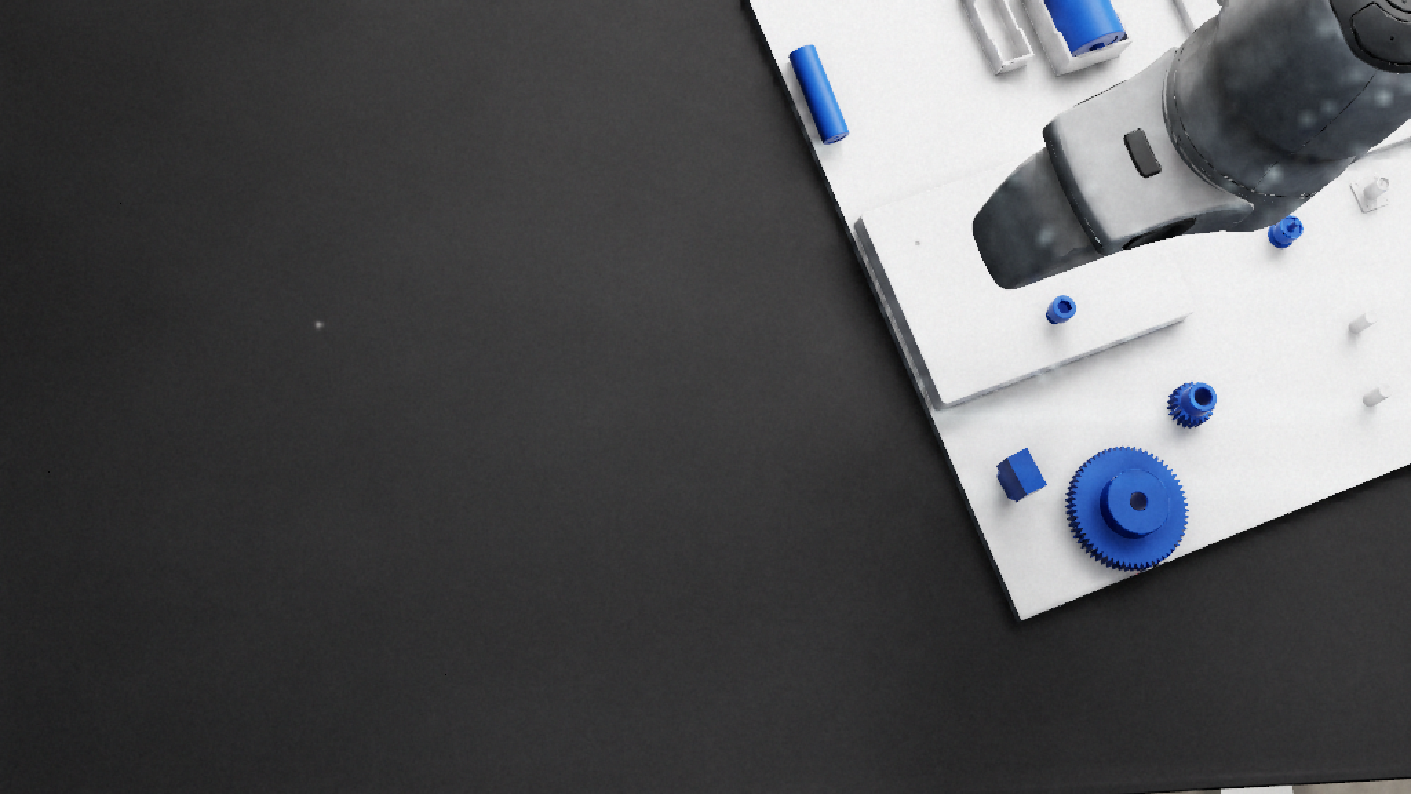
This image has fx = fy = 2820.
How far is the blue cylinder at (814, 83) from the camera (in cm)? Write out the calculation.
Actual span: about 5.2 cm
Endpoints: (799, 46), (838, 141)
Apparent span = sqrt((838 - 799)^2 + (141 - 46)^2) = 103 px
Depth = focal length * actual span / apparent span = 2820 * 5.2 / 103 = 142.4 cm
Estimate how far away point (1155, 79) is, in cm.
121.8
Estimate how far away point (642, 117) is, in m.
1.42
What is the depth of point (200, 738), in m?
1.28
